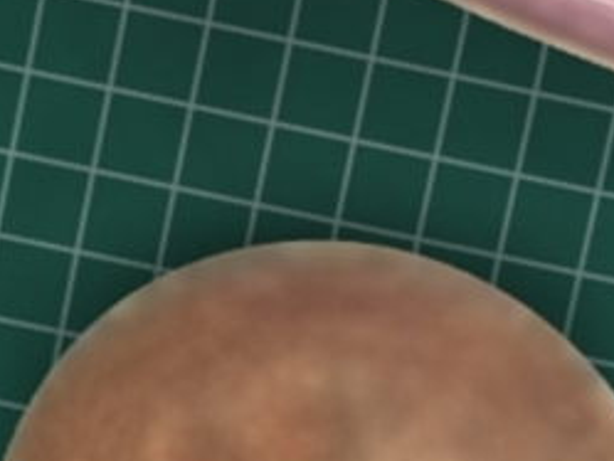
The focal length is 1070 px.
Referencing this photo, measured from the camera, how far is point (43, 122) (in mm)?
129

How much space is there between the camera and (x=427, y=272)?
10.5cm

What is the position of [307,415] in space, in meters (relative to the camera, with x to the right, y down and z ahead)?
(0.000, 0.016, 0.093)

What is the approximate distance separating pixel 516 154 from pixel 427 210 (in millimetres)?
13

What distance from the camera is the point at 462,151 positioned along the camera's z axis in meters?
0.129

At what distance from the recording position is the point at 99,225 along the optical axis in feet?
0.424

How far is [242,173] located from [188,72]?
0.045 ft

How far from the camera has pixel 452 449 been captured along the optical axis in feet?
0.295

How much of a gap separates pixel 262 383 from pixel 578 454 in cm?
2.9

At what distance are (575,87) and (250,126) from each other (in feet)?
0.129

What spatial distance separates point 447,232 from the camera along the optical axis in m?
0.129

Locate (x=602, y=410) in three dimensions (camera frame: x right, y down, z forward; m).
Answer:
(0.028, 0.017, 0.100)

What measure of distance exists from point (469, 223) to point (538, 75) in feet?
0.064

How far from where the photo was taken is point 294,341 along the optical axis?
95 mm

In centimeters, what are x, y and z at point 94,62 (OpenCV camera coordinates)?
(-2.5, -2.0, 12.9)

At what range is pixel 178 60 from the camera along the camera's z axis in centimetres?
12.9

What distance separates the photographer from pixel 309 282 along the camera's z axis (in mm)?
100
